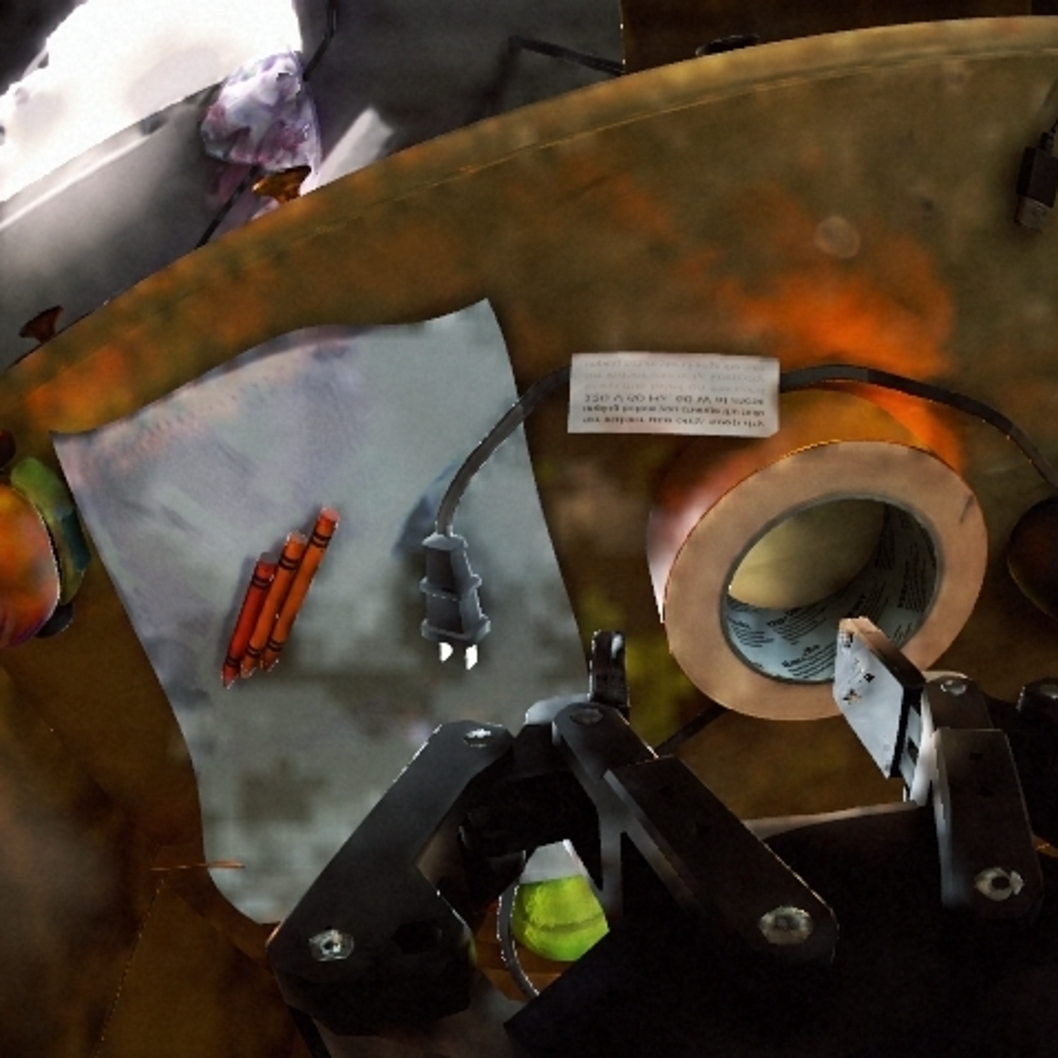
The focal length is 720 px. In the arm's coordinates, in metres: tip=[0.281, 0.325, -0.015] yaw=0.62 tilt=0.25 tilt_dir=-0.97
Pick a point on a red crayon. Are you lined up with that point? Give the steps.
Red crayon: at (235, 657)
Spot straight below the gripper: (693, 529)
Error right in the image ≈ -0.192 m
Error up in the image ≈ -0.077 m
Image right, in the arm's axes = (cos(yaw), sin(yaw)) = (cos(0.62), sin(0.62)) = (0.814, 0.581)
Image up, in the arm's axes = (-sin(yaw), cos(yaw)) = (-0.581, 0.814)
Move = error right × image right + error up × image up = -0.192 × (0.814, 0.581) + (-0.077) × (-0.581, 0.814) = (-0.112, -0.174) m
Goal = tip + move = (0.281, 0.325) + (-0.112, -0.174) = (0.169, 0.151) m
Length of the move = √((-0.112)² + (-0.174)²) = 0.207 m
Lined up (within 0.02 m)? 0.207 ≥ 0.02, so no
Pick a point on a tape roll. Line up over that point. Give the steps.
Tape roll: at (718, 504)
Spot straight below the gripper: (693, 529)
Error right in the image ≈ 0.007 m
Error up in the image ≈ 0.008 m
Image right, in the arm's axes = (cos(yaw), sin(yaw)) = (cos(0.62), sin(0.62)) = (0.814, 0.581)
Image up, in the arm's axes = (-sin(yaw), cos(yaw)) = (-0.581, 0.814)
Move = error right × image right + error up × image up = 0.007 × (0.814, 0.581) + 0.008 × (-0.581, 0.814) = (0.001, 0.011) m
Goal = tip + move = (0.281, 0.325) + (0.001, 0.011) = (0.282, 0.336) m
Length of the move = √(0.001² + 0.011²) = 0.011 m
Lined up already (within 0.02 m)? 0.011 < 0.02, so yes
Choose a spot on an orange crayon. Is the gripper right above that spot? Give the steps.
Orange crayon: at (263, 615)
Spot straight below the gripper: (693, 529)
Error right in the image ≈ -0.170 m
Error up in the image ≈ -0.054 m
Image right, in the arm's axes = (cos(yaw), sin(yaw)) = (cos(0.62), sin(0.62)) = (0.814, 0.581)
Image up, in the arm's axes = (-sin(yaw), cos(yaw)) = (-0.581, 0.814)
Move = error right × image right + error up × image up = -0.170 × (0.814, 0.581) + (-0.054) × (-0.581, 0.814) = (-0.107, -0.143) m
Goal = tip + move = (0.281, 0.325) + (-0.107, -0.143) = (0.174, 0.182) m
Length of the move = √((-0.107)² + (-0.143)²) = 0.179 m
Lined up (within 0.02 m)? 0.179 ≥ 0.02, so no
